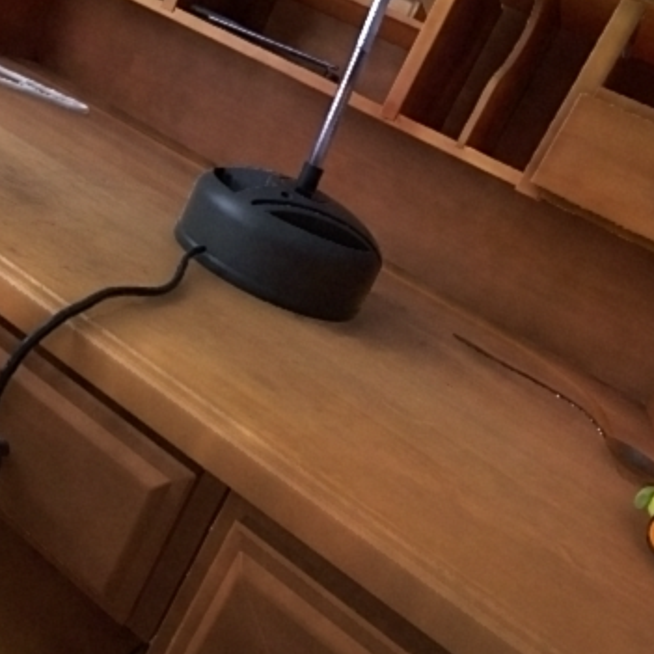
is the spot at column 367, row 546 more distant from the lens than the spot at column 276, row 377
No.
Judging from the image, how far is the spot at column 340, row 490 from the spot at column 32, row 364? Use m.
Around 0.177m.
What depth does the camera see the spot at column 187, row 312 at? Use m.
Around 0.395m.
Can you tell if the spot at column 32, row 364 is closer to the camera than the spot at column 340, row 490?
No.
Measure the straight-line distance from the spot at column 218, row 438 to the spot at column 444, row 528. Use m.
Around 0.111m.
